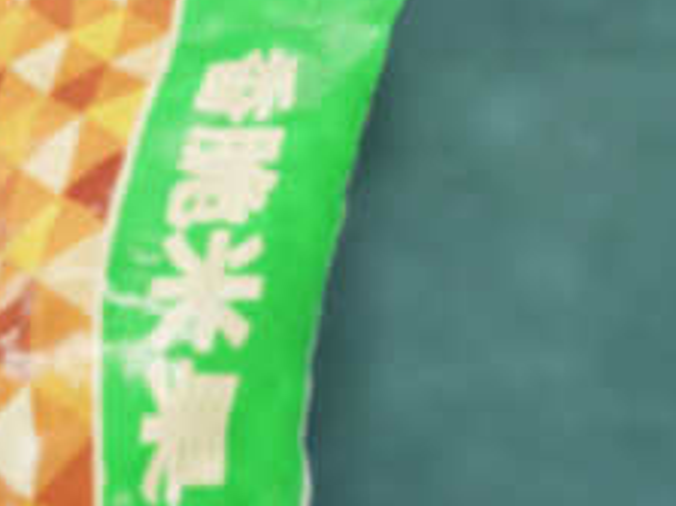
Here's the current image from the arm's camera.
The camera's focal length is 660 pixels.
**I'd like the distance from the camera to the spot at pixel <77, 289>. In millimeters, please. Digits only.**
90

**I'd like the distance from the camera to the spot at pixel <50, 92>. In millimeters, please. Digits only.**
109

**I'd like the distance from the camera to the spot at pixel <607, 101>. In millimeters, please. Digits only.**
161

